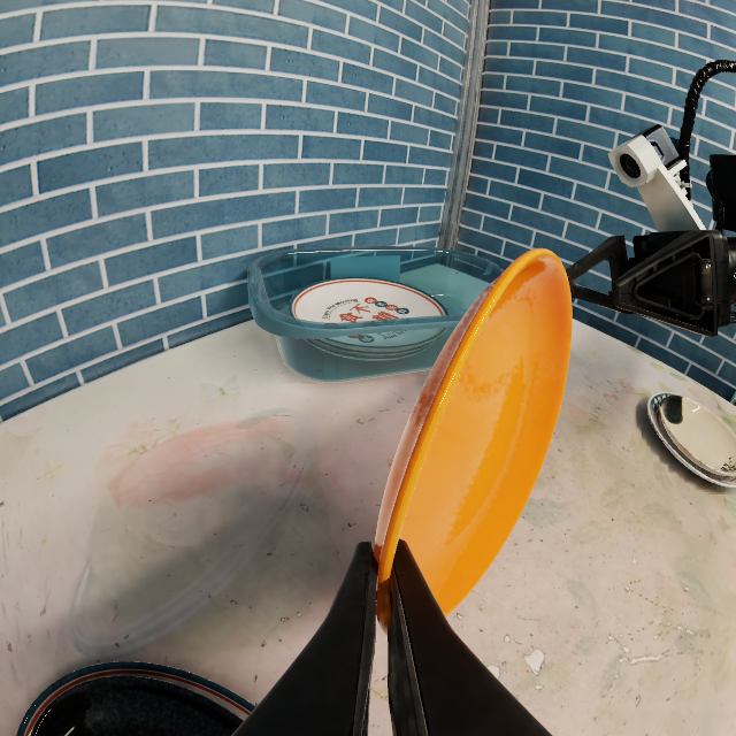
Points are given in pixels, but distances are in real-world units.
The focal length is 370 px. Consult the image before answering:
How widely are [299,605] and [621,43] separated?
36.00 inches

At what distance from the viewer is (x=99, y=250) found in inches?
12.53

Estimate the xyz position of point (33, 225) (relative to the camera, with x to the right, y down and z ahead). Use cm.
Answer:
(-33.6, -14.3, 24.7)

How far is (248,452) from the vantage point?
29.8 centimetres

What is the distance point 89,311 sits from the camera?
0.34 m

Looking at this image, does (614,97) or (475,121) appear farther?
(475,121)

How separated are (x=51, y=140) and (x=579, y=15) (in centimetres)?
86.2

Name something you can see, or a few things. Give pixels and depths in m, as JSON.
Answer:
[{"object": "cream plate", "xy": [714, 438], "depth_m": 0.339}, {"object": "orange plate", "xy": [521, 331], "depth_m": 0.144}]

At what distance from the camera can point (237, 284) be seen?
486 millimetres

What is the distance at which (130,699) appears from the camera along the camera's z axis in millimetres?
110

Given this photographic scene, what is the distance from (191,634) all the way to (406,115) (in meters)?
0.74

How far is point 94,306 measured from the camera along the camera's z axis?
0.34 m

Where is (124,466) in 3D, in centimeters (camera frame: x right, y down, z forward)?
(-20.7, 8.4, 26.2)

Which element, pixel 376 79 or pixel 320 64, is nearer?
pixel 320 64

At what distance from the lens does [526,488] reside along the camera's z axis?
0.18 metres

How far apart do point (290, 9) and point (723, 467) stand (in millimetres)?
786

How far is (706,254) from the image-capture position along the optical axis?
15.2 centimetres

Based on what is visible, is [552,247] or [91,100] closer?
[91,100]
